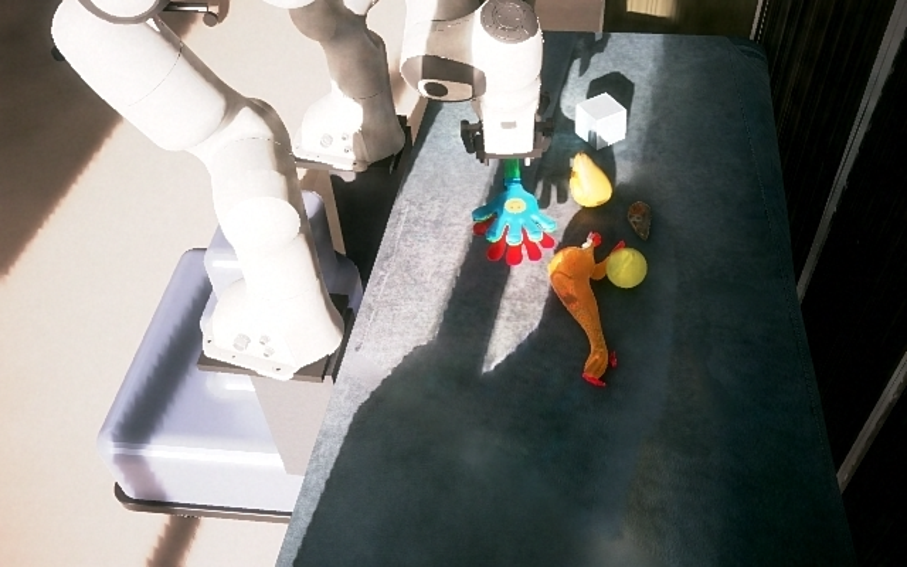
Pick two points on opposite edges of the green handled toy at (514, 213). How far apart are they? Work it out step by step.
Actual size ≈ 10.8 cm
Endpoints: (477, 235), (536, 201)
Apparent size = √((536 - 477)² + (235 - 201)²) = 68 px
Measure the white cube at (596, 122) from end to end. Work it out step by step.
Actual size ≈ 11.1 cm
Endpoints: (575, 131), (626, 111)
Apparent size = √((626 - 575)² + (131 - 111)²) = 55 px
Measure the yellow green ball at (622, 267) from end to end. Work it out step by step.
Actual size ≈ 6.5 cm
Endpoints: (606, 267), (647, 267)
Apparent size = 647 - 606 = 41 px
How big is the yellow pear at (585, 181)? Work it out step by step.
Actual size ≈ 8.7 cm
Endpoints: (572, 167), (605, 202)
Apparent size = √((605 - 572)² + (202 - 167)²) = 48 px
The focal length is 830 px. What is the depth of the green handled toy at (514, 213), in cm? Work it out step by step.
Distance = focal length × actual size / apparent size = 830 × 10.8 / 68 = 131.8 cm
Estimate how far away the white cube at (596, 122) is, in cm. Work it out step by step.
Distance = focal length × actual size / apparent size = 830 × 11.1 / 55 = 167.5 cm
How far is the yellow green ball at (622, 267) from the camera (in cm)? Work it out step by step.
Distance = focal length × actual size / apparent size = 830 × 6.5 / 41 = 131.6 cm
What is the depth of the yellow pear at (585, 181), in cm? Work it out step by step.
Distance = focal length × actual size / apparent size = 830 × 8.7 / 48 = 150.4 cm
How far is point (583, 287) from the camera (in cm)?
131.7
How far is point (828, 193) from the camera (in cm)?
162.0
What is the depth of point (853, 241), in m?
1.475
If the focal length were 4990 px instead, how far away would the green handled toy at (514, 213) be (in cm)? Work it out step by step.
Distance = focal length × actual size / apparent size = 4990 × 10.8 / 68 = 792.5 cm
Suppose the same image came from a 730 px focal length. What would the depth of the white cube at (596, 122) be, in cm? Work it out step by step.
Distance = focal length × actual size / apparent size = 730 × 11.1 / 55 = 147.3 cm
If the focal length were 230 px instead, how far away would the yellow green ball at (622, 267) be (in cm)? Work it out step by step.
Distance = focal length × actual size / apparent size = 230 × 6.5 / 41 = 36.5 cm
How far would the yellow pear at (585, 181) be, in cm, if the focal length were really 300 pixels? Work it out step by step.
Distance = focal length × actual size / apparent size = 300 × 8.7 / 48 = 54.4 cm
